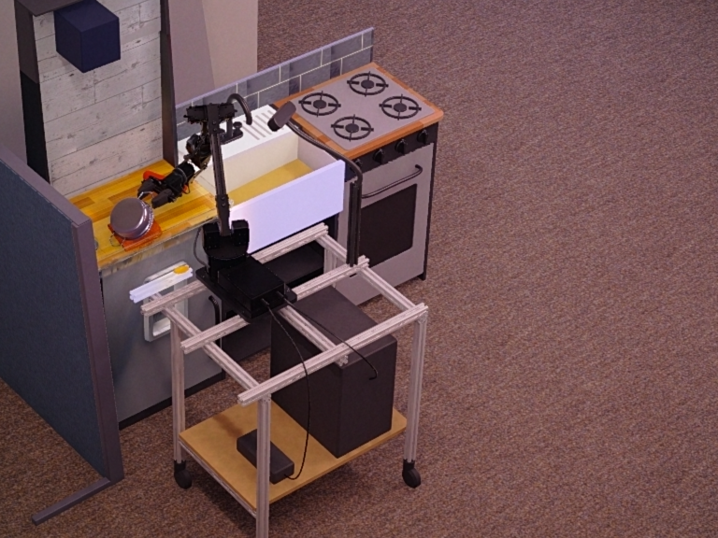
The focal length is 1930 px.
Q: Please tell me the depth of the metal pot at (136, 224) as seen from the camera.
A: I'd estimate 4.2 m.
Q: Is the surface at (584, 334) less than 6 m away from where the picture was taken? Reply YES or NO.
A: YES
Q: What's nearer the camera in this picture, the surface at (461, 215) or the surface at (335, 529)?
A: The nearer one is the surface at (335, 529).
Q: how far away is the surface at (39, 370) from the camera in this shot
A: 4.4 m.
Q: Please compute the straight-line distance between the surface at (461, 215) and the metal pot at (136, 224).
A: Looks like 1.3 m.
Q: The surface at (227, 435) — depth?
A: Depth: 4.3 m.
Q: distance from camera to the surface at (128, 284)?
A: Depth: 4.3 m.
